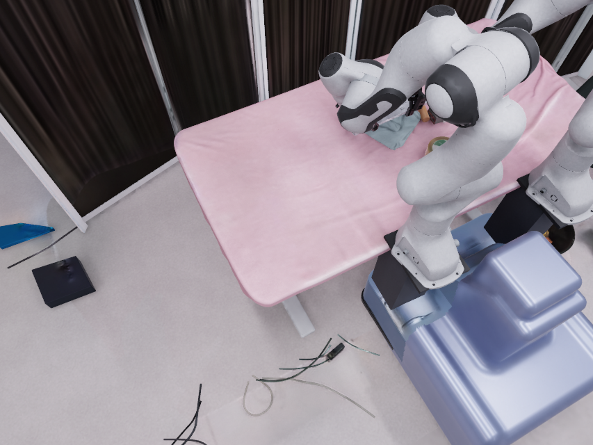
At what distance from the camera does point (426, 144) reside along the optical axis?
1633 millimetres

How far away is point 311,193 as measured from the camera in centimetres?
153.1

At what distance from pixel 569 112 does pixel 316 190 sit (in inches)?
38.23

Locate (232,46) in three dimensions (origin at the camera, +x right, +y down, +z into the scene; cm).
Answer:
(-24.1, -65.9, 176.5)

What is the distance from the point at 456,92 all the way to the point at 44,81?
4.858ft

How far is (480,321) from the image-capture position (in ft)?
5.009

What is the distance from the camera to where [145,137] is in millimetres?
2181

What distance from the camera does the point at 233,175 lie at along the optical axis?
61.76 inches

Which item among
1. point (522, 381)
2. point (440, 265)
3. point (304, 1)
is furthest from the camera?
point (304, 1)

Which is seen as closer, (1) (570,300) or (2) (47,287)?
(1) (570,300)

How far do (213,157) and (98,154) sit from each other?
0.745 metres

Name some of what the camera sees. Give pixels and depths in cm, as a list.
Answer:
- flat blue slab (7,238): 225.1 cm
- black case (53,282): 209.7 cm

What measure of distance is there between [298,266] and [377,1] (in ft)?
4.682

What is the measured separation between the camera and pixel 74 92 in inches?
69.84

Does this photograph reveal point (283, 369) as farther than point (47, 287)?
No

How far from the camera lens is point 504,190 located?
1538 millimetres

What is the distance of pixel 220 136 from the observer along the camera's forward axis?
1.654 m

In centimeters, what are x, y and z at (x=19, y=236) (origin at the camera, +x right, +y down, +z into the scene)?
(-134.4, 6.5, 225.9)
